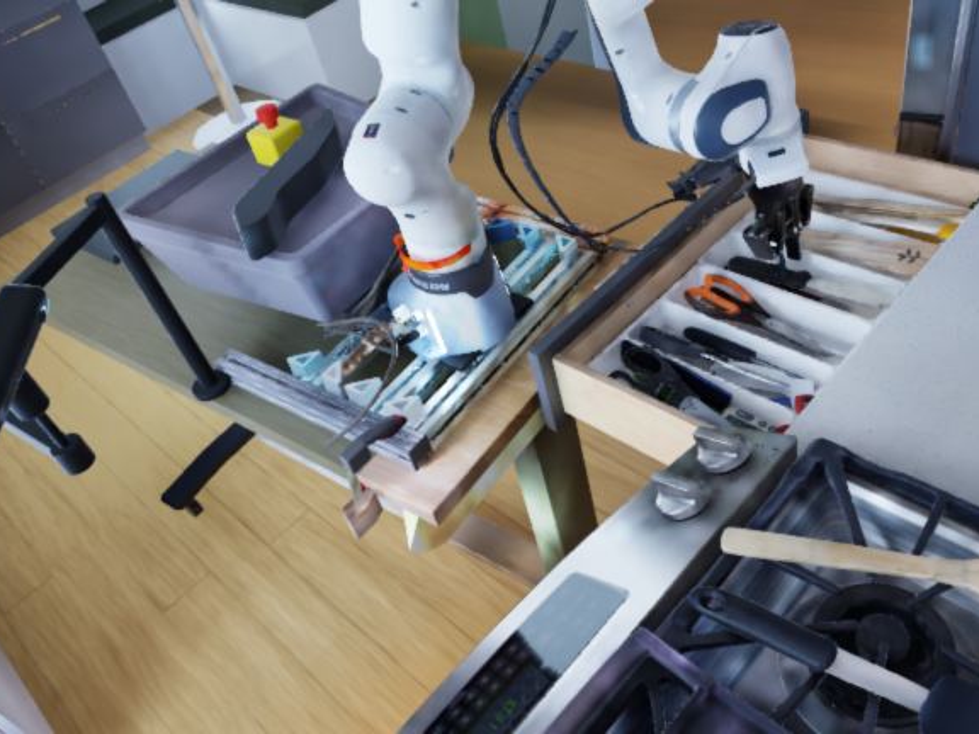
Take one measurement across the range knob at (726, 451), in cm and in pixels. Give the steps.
Physical size ≈ 5.3 cm
Endpoints: (698, 451), (750, 451)
Size in pixels = 750 - 698 = 52 px
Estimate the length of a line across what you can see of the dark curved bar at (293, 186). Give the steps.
Physical size ≈ 7.7 cm
Endpoints: (271, 166), (310, 201)
Size in pixels = √((310 - 271)² + (201 - 166)²) = 52 px
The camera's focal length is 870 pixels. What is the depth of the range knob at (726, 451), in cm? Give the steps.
Distance = focal length · physical size / size in pixels = 870 · 5.3 / 52 = 88.7 cm
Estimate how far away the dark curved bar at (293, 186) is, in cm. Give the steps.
Distance = focal length · physical size / size in pixels = 870 · 7.7 / 52 = 128.8 cm
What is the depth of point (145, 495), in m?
2.36
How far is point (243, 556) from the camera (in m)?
2.12
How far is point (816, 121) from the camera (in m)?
2.95
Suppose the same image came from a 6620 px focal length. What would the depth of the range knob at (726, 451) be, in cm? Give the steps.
Distance = focal length · physical size / size in pixels = 6620 · 5.3 / 52 = 674.7 cm
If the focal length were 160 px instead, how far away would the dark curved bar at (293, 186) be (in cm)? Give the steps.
Distance = focal length · physical size / size in pixels = 160 · 7.7 / 52 = 23.7 cm
